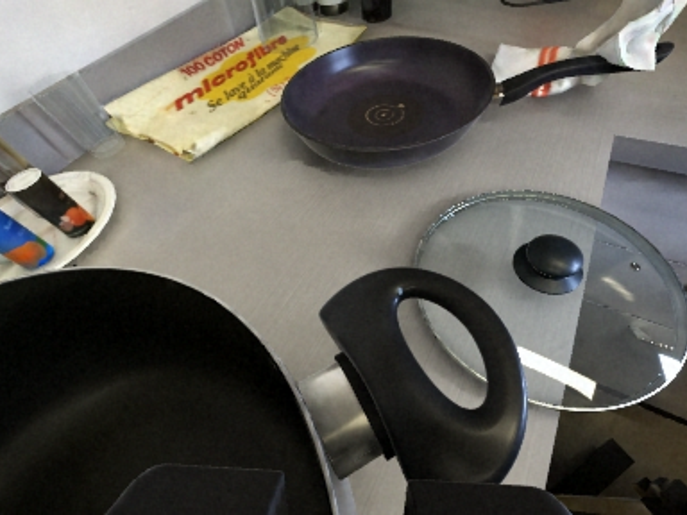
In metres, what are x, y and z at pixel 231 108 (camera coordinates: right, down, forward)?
(-0.205, -0.276, 0.606)

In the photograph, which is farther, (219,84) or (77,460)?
(219,84)

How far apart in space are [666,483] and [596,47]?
52.5 cm

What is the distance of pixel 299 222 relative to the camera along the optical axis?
426 millimetres

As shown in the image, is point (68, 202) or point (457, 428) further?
point (68, 202)

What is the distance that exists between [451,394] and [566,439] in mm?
1043

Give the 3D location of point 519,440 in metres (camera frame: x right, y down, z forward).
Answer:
(0.051, 0.052, 0.092)

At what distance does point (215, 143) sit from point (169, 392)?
0.440m

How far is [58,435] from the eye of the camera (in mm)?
207

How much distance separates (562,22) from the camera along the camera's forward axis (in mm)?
638

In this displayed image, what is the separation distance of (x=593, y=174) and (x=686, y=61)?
1.092 ft

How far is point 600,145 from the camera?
43.0cm

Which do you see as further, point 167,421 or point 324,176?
point 324,176

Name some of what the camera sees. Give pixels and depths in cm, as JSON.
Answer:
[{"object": "clear glass", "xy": [68, 106], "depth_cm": 49.8}, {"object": "black small canister", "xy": [49, 208], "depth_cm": 42.1}, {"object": "blue small canister", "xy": [16, 245], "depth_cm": 41.1}, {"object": "dark frying pan", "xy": [407, 108], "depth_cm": 52.5}]

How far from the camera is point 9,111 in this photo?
1.647 feet

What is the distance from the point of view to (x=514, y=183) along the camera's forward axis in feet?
1.355

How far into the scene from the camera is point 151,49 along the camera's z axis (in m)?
0.629

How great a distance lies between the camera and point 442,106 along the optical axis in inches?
20.27
